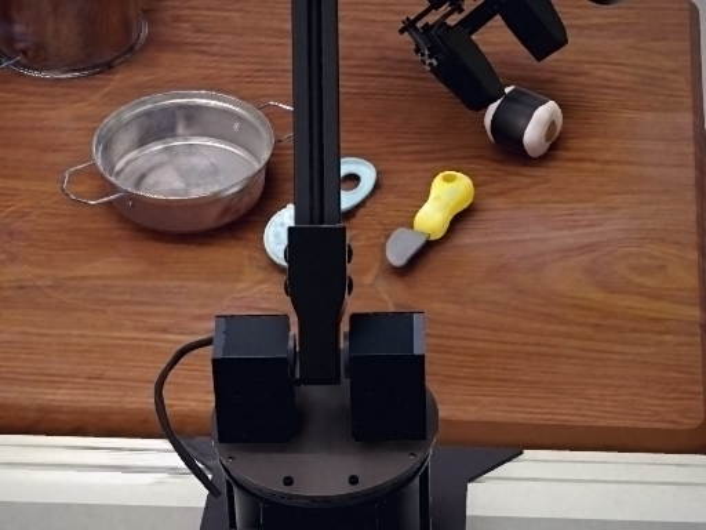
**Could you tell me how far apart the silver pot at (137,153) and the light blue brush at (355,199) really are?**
About 0.13 meters.

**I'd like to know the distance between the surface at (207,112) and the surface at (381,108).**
About 0.11 meters.

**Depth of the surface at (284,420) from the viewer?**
About 1.13 meters.

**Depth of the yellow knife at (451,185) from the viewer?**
About 1.43 meters.

